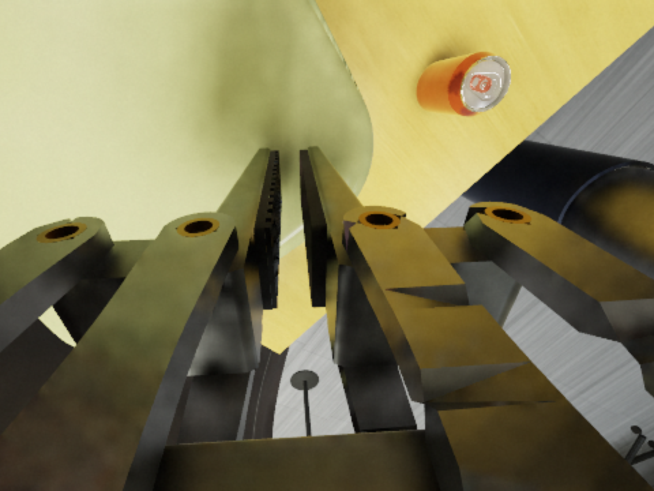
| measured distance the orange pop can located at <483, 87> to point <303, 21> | 30 centimetres |
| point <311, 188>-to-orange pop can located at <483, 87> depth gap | 26 centimetres |
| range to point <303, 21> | 10 centimetres |
